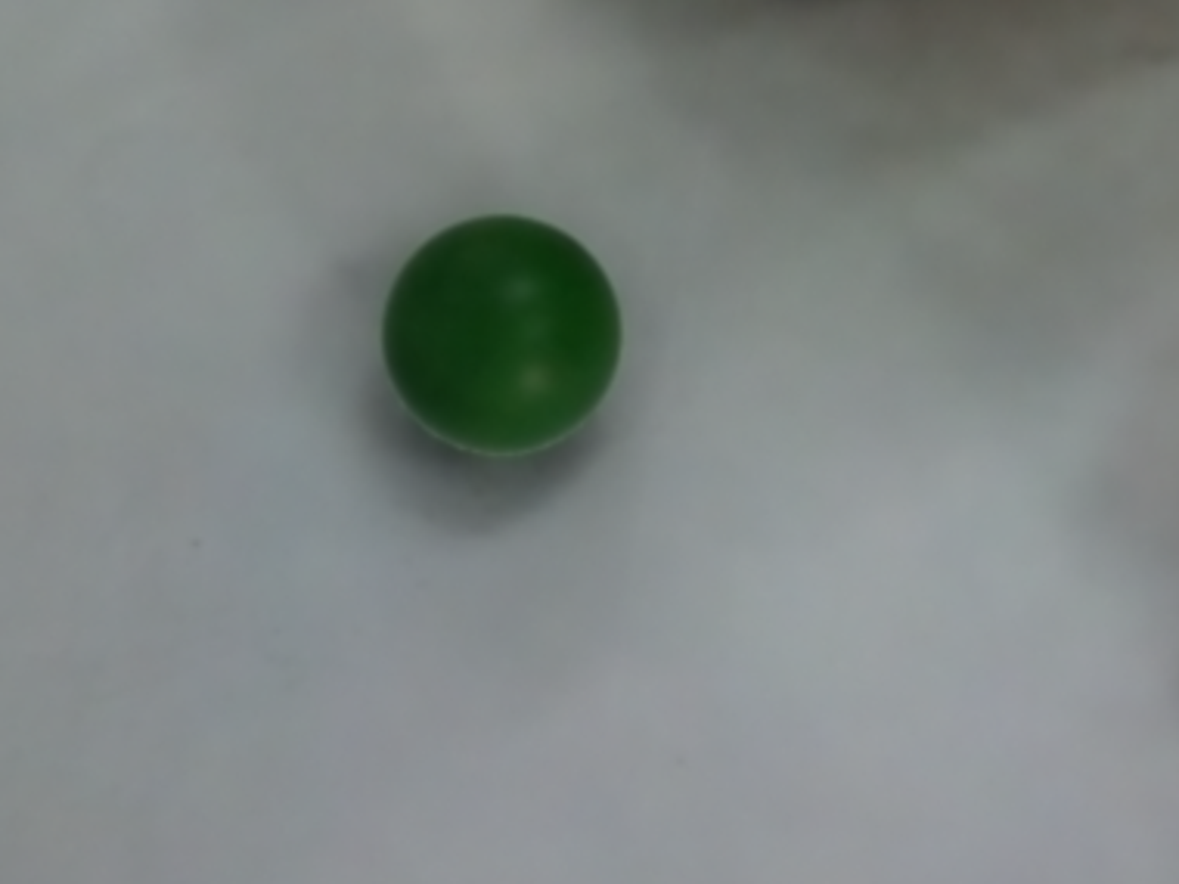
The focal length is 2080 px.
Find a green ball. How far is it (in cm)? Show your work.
Location: (510, 376)
Edge pixels: (415, 249), (586, 419)
Size in the image = √((586 - 415)² + (419 - 249)²) = 241 px
Actual size ≈ 4.3 cm
Depth = focal length × actual size / size in the image = 2080 × 4.3 / 241 = 37.1 cm
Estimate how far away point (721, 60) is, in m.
0.437
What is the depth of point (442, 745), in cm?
36.9
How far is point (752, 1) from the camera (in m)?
0.444
